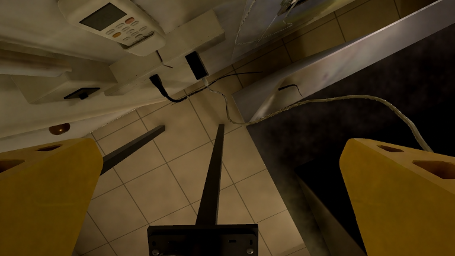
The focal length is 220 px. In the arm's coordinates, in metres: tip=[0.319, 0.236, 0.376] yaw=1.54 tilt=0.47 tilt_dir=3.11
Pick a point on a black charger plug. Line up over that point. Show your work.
Black charger plug: at (199, 70)
Spot straight below the gripper: (225, 99)
Offset right in the image: about -0.050 m
Offset up in the image: about 0.052 m
Image right, in the arm's axes = (cos(yaw), sin(yaw)) = (cos(1.54), sin(1.54)) = (0.031, 1.000)
Image up, in the arm's axes = (-sin(yaw), cos(yaw)) = (-1.000, 0.031)
Move = offset right * image right + offset up * image up = -0.050 * (0.031, 1.000) + 0.052 * (-1.000, 0.031) = (-0.054, -0.048) m
Goal = tip + move = (0.319, 0.236) + (-0.054, -0.048) = (0.265, 0.188) m
Distance to move = sqrt((-0.054)^2 + (-0.048)^2) = 0.072 m
Lined up to begin with (within 0.02 m)? 0.072 >= 0.02, so no
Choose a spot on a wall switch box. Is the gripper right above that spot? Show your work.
Wall switch box: at (92, 82)
Spot straight below the gripper: (225, 99)
Offset right in the image: about -0.188 m
Offset up in the image: about 0.028 m
Image right, in the arm's axes = (cos(yaw), sin(yaw)) = (cos(1.54), sin(1.54)) = (0.031, 1.000)
Image up, in the arm's axes = (-sin(yaw), cos(yaw)) = (-1.000, 0.031)
Move = offset right * image right + offset up * image up = -0.188 * (0.031, 1.000) + 0.028 * (-1.000, 0.031) = (-0.034, -0.187) m
Goal = tip + move = (0.319, 0.236) + (-0.034, -0.187) = (0.285, 0.049) m
Distance to move = sqrt((-0.034)^2 + (-0.187)^2) = 0.190 m
Lined up (within 0.02 m)? 0.190 >= 0.02, so no
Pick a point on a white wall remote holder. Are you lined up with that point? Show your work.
White wall remote holder: at (147, 46)
Spot straight below the gripper: (225, 99)
Offset right in the image: about -0.111 m
Offset up in the image: about 0.080 m
Image right, in the arm's axes = (cos(yaw), sin(yaw)) = (cos(1.54), sin(1.54)) = (0.031, 1.000)
Image up, in the arm's axes = (-sin(yaw), cos(yaw)) = (-1.000, 0.031)
Move = offset right * image right + offset up * image up = -0.111 * (0.031, 1.000) + 0.080 * (-1.000, 0.031) = (-0.083, -0.109) m
Goal = tip + move = (0.319, 0.236) + (-0.083, -0.109) = (0.236, 0.127) m
Distance to move = sqrt((-0.083)^2 + (-0.109)^2) = 0.137 m
Lined up (within 0.02 m)? 0.137 >= 0.02, so no
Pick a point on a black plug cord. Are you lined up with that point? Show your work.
Black plug cord: at (156, 82)
Spot straight below the gripper: (225, 99)
Offset right in the image: about -0.135 m
Offset up in the image: about 0.031 m
Image right, in the arm's axes = (cos(yaw), sin(yaw)) = (cos(1.54), sin(1.54)) = (0.031, 1.000)
Image up, in the arm's axes = (-sin(yaw), cos(yaw)) = (-1.000, 0.031)
Move = offset right * image right + offset up * image up = -0.135 * (0.031, 1.000) + 0.031 * (-1.000, 0.031) = (-0.035, -0.134) m
Goal = tip + move = (0.319, 0.236) + (-0.035, -0.134) = (0.284, 0.102) m
Distance to move = sqrt((-0.035)^2 + (-0.134)^2) = 0.138 m
Lined up (within 0.02 m)? 0.138 >= 0.02, so no
